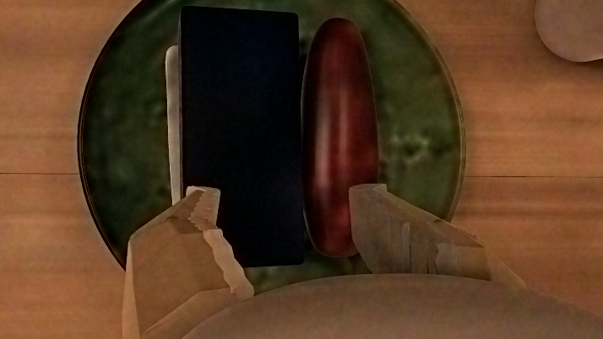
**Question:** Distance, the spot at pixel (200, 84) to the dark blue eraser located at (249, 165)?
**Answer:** I get 0.045 metres.

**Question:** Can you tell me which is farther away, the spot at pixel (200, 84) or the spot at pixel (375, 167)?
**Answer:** That's the spot at pixel (375, 167).

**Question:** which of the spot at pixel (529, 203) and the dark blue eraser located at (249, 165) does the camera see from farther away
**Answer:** Probably the spot at pixel (529, 203).

